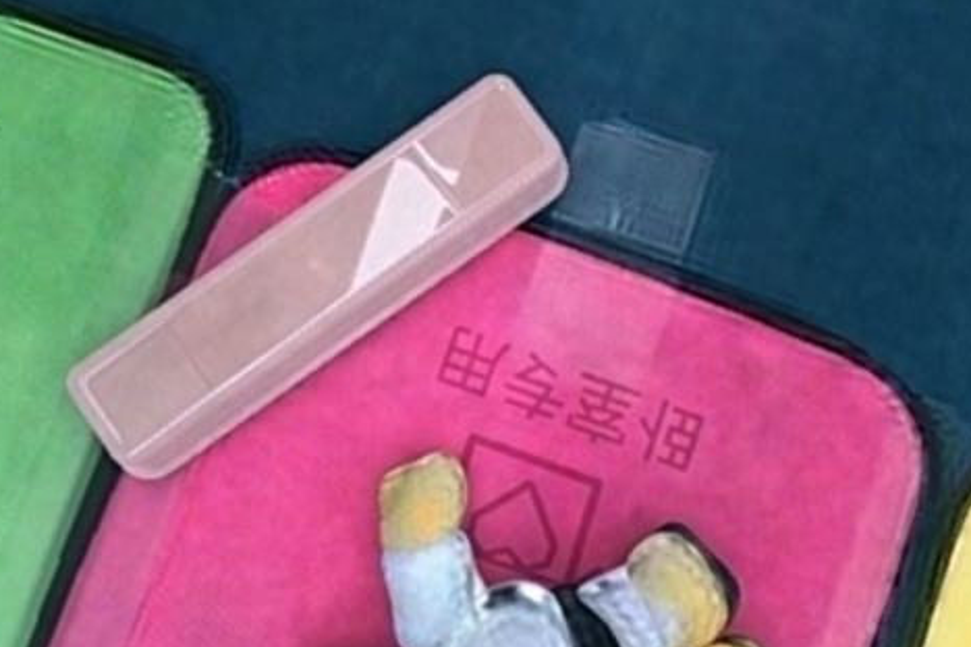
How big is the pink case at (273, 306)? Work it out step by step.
True size ~ 18.9 cm
Opposite edges: (95, 433), (539, 117)
Size in pixels = sqrt((539 - 95)**2 + (433 - 117)**2) = 545 px
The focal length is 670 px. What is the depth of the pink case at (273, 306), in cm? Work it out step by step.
Distance = focal length * true size / size in pixels = 670 * 18.9 / 545 = 23.2 cm
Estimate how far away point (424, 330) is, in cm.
25.9
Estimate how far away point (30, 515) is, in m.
0.26
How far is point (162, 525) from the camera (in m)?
0.26
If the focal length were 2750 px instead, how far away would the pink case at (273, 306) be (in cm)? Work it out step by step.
Distance = focal length * true size / size in pixels = 2750 * 18.9 / 545 = 95.4 cm
